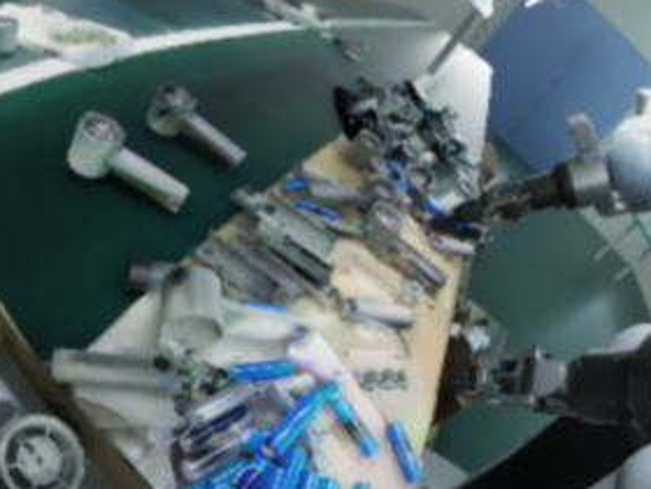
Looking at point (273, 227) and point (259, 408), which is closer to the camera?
point (259, 408)

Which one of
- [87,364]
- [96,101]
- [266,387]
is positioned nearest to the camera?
[87,364]

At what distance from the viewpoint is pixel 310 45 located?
1212mm

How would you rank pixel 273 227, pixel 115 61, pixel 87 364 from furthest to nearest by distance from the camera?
1. pixel 115 61
2. pixel 273 227
3. pixel 87 364

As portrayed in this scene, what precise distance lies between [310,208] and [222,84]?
347mm

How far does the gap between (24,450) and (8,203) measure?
277 millimetres

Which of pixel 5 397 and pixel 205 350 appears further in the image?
pixel 205 350

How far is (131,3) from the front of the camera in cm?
82.8

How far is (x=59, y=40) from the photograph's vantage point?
0.566m

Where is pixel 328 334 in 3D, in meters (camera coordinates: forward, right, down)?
(0.483, 0.004, 0.098)

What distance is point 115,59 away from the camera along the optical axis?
638mm

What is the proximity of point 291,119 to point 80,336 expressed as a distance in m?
0.580

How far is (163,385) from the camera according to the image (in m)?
0.315

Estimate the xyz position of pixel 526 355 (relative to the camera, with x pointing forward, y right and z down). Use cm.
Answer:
(26.9, 13.3, 7.1)

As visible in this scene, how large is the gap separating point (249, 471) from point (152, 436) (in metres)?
0.079

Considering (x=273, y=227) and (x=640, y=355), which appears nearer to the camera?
(x=640, y=355)

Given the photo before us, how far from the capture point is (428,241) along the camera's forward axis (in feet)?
2.464

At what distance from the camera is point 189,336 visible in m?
0.381

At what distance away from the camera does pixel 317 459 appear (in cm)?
34.7

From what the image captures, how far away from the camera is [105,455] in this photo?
0.241 m

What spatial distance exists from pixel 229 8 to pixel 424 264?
905mm

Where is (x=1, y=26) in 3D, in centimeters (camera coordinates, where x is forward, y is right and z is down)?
(45.8, -44.4, -31.5)

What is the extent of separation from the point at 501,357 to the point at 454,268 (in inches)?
18.05
